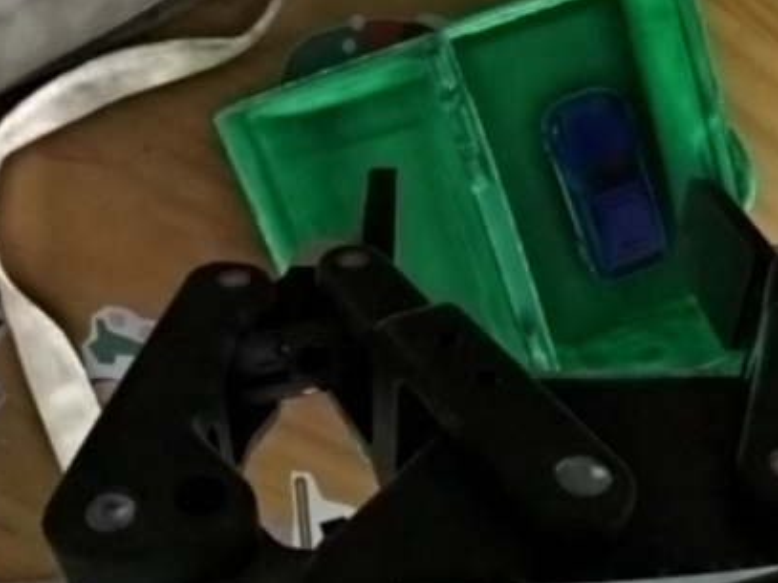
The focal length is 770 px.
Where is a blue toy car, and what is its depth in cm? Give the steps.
Pixel: (605, 159)
Edges: (576, 94), (637, 273)
Span in the image = √((637 − 576)² + (273 − 94)²) = 189 px
True span ≈ 6.8 cm
Depth = focal length × true span / span in the image = 770 × 6.8 / 189 = 27.7 cm
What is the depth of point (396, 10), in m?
0.263
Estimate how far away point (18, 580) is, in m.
0.323
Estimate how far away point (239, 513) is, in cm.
7.7
